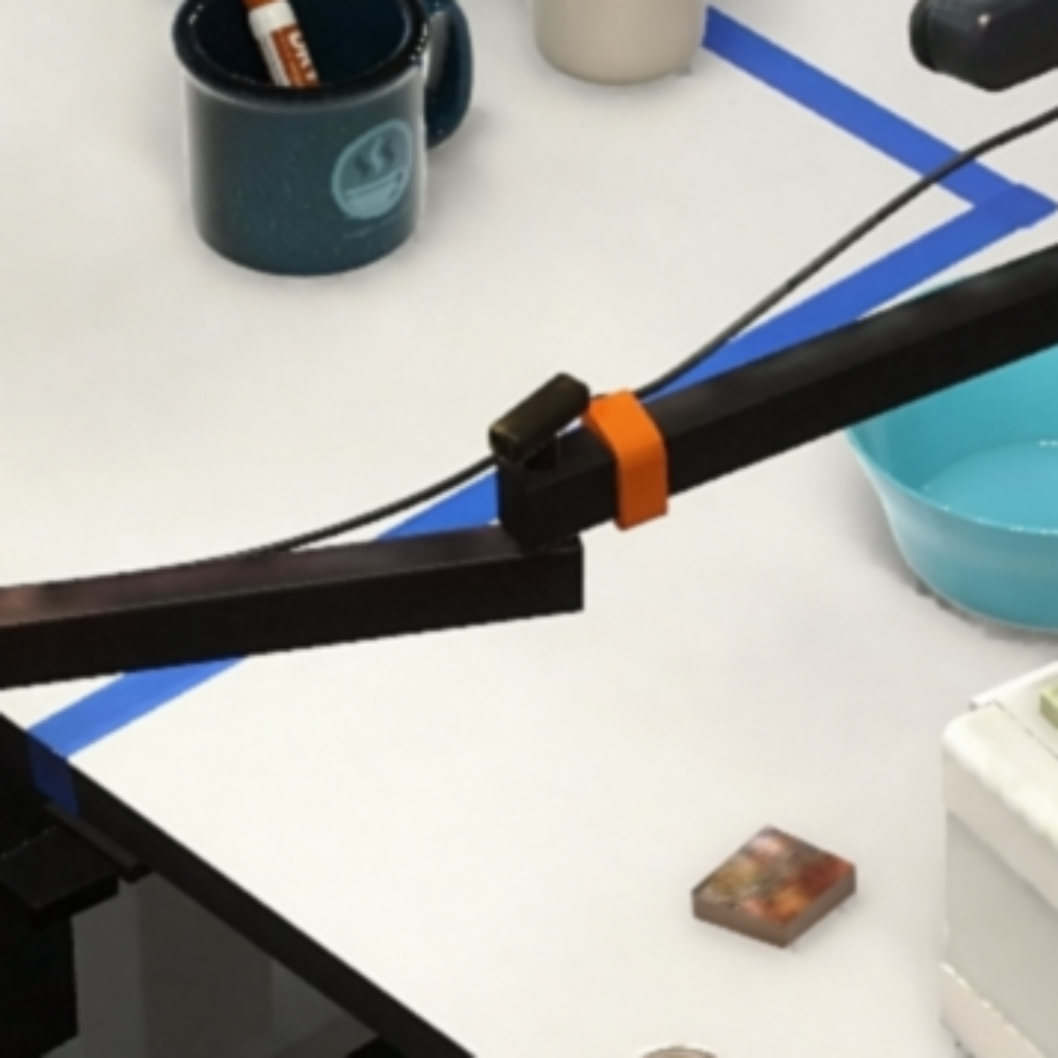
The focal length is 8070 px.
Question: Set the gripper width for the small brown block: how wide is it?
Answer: 5 cm

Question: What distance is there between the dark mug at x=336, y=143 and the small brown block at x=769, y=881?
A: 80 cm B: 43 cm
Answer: B

